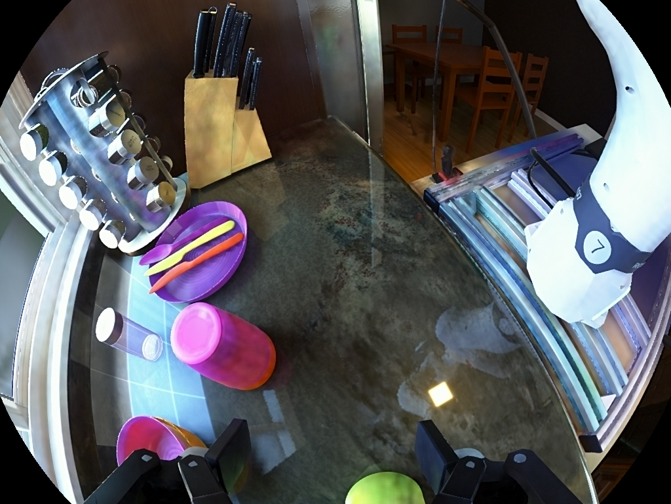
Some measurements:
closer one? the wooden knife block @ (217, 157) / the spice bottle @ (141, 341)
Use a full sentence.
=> Of the wooden knife block @ (217, 157) and the spice bottle @ (141, 341), the camera is closer to the spice bottle.
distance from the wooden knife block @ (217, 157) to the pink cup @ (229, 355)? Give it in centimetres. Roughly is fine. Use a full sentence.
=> From the wooden knife block @ (217, 157) to the pink cup @ (229, 355) it is 37 cm.
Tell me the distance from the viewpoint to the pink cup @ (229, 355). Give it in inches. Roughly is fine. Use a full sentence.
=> From the lens, the pink cup @ (229, 355) is about 7 in away.
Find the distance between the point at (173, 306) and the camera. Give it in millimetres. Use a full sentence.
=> The camera is separated from the point at (173, 306) by 309 mm.
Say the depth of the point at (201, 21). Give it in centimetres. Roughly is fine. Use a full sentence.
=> The camera is separated from the point at (201, 21) by 22 cm.
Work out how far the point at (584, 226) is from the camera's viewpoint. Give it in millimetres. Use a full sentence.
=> Measured from the camera, the point at (584, 226) is 162 mm away.
